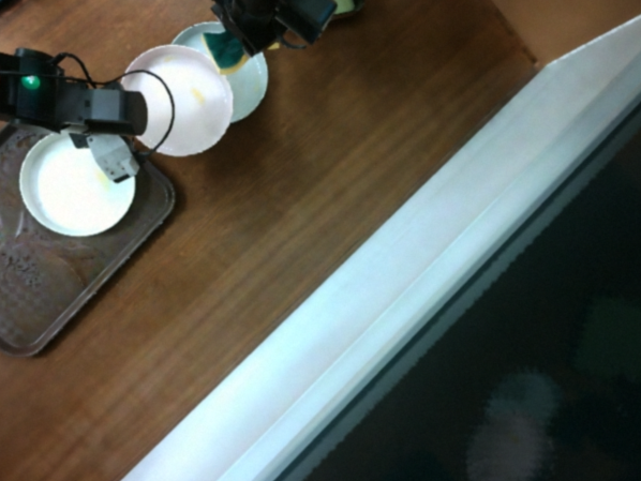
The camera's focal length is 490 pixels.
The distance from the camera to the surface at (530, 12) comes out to 0.965 metres.
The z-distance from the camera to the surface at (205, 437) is 0.728 metres.
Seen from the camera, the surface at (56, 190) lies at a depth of 0.852 metres.
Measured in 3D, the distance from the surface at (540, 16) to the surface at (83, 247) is 0.966 metres.
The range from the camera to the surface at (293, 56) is 0.934 metres.
